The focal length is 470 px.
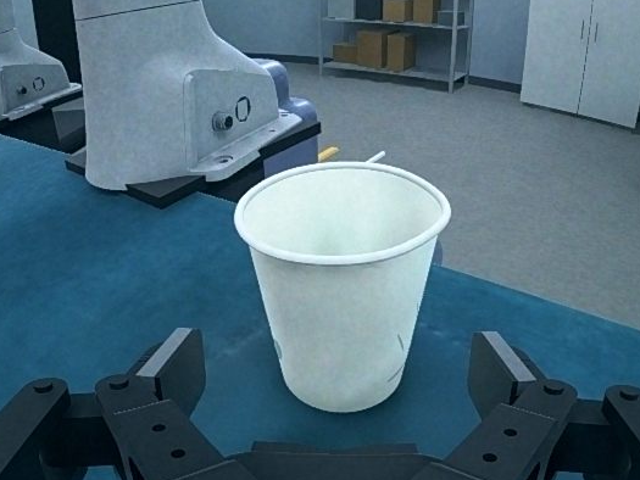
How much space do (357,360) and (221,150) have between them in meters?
0.281

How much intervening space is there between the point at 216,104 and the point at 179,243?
0.458 ft

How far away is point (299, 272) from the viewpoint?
14.1cm

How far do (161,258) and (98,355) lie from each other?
0.085 meters

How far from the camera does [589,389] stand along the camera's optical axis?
0.181 m

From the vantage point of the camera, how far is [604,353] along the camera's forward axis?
0.198 meters

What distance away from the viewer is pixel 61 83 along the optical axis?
0.710 meters

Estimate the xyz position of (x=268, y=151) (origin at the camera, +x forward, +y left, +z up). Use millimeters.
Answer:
(420, 46, 80)

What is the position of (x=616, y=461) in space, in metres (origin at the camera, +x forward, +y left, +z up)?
(0.086, -0.069, -0.051)

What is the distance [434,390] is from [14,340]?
0.219 m

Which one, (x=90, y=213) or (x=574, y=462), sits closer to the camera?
(x=574, y=462)

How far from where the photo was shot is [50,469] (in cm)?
9.1

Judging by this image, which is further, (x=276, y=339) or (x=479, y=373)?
(x=276, y=339)

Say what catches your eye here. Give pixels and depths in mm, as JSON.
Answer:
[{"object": "white paper cup", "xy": [365, 273], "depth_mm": 139}]

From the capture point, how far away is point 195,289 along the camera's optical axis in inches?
10.06

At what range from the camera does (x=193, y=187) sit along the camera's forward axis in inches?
14.10

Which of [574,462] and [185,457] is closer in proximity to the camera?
[185,457]

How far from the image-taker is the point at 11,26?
601 millimetres
